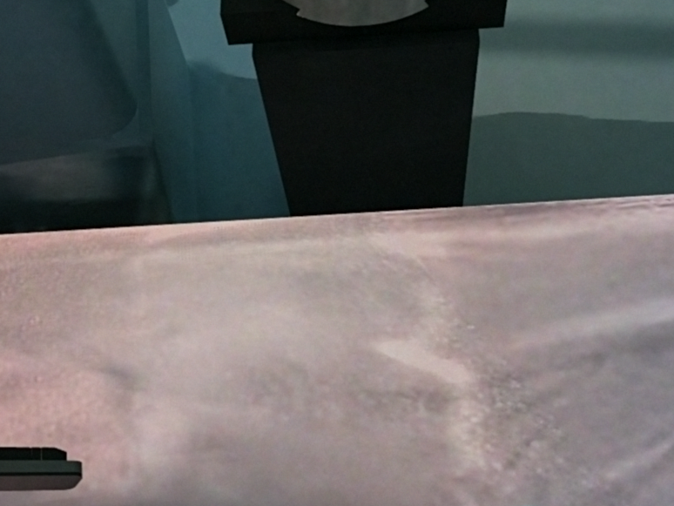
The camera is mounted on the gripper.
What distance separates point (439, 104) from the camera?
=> Around 60.1 centimeters.
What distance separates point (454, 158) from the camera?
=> Around 65.9 centimeters.
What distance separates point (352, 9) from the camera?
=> Around 52.1 centimeters.
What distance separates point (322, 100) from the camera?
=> Around 59.5 centimeters.
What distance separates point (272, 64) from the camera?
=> Around 56.1 centimeters.
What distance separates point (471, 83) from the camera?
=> Around 58.1 centimeters.
